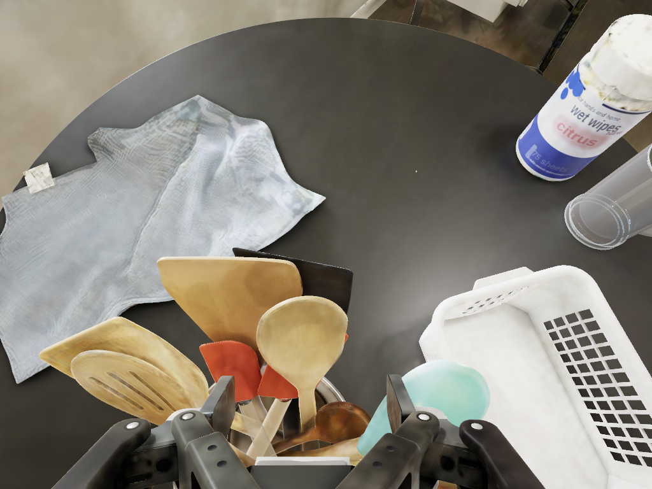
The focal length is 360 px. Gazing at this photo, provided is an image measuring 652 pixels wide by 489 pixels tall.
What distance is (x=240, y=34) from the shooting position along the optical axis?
683 millimetres

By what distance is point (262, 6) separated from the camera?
3.917 ft

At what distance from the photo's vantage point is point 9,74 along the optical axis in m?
0.719

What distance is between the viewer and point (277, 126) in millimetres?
603

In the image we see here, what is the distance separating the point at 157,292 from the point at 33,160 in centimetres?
66.5

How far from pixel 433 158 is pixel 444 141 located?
1.60 inches

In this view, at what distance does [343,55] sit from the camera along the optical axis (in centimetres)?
67.5

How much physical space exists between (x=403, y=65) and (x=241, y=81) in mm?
300

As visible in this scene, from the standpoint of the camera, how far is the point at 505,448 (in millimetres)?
120

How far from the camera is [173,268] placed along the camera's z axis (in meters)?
0.215

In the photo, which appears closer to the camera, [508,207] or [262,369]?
[262,369]

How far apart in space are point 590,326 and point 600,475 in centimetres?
18.0

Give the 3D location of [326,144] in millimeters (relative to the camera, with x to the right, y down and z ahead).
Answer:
(1, -166, 593)

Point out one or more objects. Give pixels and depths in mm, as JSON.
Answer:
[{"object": "white basket", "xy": [521, 387], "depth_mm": 456}, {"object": "wooden spoon", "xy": [290, 339], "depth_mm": 236}, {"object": "black chair", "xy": [575, 11], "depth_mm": 974}, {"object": "white lidded wipes canister", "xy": [606, 85], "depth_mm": 434}]

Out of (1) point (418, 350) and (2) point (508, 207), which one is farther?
(2) point (508, 207)

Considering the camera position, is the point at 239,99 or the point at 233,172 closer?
the point at 233,172

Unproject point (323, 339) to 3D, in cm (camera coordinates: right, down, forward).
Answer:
(-0.2, 6.4, 24.3)

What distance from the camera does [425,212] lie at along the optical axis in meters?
0.552
